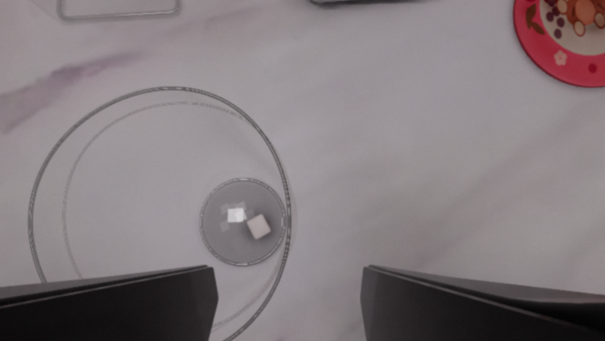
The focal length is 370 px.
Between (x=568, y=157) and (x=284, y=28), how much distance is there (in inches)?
9.35

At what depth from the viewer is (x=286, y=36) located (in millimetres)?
295

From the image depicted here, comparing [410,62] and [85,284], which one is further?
[410,62]

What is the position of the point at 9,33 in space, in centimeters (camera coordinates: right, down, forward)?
(-23.5, -11.0, 30.0)

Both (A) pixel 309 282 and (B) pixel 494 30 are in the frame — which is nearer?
(A) pixel 309 282

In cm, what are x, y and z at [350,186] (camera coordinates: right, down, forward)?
(3.6, 1.2, 27.5)

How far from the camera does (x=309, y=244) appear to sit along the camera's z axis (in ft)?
0.88

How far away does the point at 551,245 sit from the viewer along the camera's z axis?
265 mm

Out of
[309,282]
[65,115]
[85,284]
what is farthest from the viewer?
[65,115]

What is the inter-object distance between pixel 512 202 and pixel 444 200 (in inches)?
1.92

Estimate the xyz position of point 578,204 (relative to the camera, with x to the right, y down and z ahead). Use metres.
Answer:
(0.201, 0.025, 0.269)

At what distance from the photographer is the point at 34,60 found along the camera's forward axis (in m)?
0.30

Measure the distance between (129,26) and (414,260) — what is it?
0.934 ft

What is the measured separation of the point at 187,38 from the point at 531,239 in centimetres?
30.1

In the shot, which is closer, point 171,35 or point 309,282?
point 309,282

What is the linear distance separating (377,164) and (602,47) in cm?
19.8

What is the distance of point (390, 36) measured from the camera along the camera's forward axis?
0.29 meters

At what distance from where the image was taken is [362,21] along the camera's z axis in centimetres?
29.6

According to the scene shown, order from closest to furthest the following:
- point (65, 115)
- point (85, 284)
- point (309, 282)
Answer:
1. point (85, 284)
2. point (309, 282)
3. point (65, 115)

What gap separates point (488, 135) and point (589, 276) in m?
0.12

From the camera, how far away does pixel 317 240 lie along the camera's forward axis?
269mm

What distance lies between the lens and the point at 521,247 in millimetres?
265

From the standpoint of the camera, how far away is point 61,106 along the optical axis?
28.9 cm
